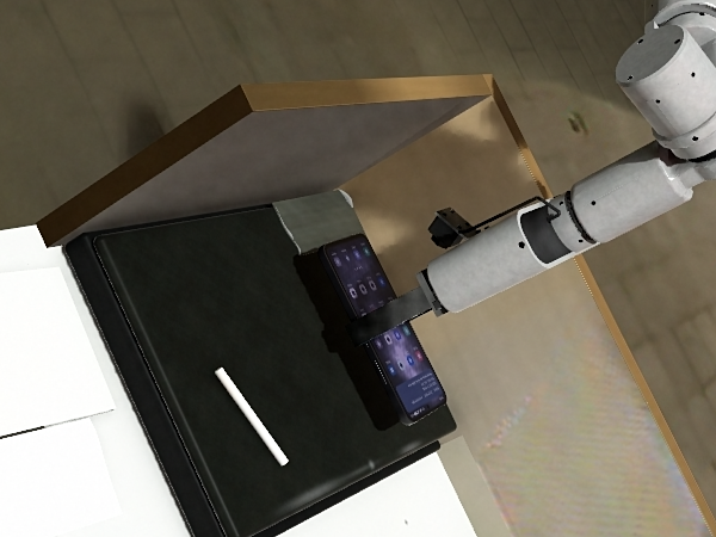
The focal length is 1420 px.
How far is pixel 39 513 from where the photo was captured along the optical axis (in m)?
0.916

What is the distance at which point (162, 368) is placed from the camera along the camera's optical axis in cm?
101.4

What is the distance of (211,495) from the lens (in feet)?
3.288

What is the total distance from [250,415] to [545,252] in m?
0.252

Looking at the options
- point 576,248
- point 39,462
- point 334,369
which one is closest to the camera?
point 39,462

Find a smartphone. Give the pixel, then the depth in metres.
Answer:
(409,358), 1.199 metres

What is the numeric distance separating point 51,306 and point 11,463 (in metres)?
0.137

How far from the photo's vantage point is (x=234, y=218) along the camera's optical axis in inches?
45.93

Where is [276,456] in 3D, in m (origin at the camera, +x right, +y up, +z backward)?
(-0.061, -0.141, -1.066)

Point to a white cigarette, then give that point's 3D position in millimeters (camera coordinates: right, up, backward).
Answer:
(260,430), at (-73, -121, -1061)

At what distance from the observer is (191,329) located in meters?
1.058

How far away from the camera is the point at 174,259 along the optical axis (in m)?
1.079

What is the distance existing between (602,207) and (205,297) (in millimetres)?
308

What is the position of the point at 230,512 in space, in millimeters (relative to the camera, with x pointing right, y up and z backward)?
(-90, -172, -1002)

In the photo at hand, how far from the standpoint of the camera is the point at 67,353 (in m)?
0.996

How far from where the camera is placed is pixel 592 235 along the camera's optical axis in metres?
1.072

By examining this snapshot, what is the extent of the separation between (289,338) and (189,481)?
183mm

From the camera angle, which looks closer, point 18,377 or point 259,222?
point 18,377

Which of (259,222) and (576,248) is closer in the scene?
(576,248)
